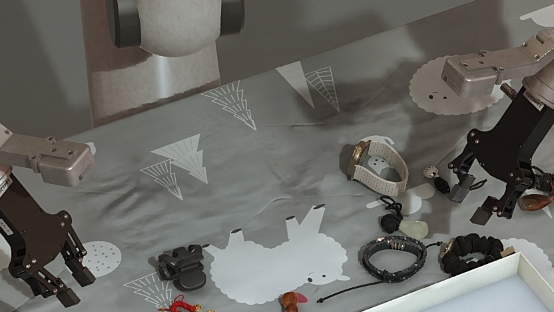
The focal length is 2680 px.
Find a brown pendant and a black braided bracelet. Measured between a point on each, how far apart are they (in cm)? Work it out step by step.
Brown pendant: pixel (533, 199), depth ≈ 302.1 cm
Black braided bracelet: pixel (368, 251), depth ≈ 296.7 cm
Gap across the image ≈ 19.7 cm
Depth gap = 302.1 − 296.7 = 5.4 cm
Straight-line distance = √(gap across the image² + depth gap²) = √(19.7² + 5.4²) = 20.4 cm
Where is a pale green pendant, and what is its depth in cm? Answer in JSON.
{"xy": [406, 227], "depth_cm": 299.2}
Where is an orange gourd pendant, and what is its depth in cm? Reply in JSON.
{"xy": [289, 301], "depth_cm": 290.5}
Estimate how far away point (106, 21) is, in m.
3.378
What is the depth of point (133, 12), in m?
3.080
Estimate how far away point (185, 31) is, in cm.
308.3
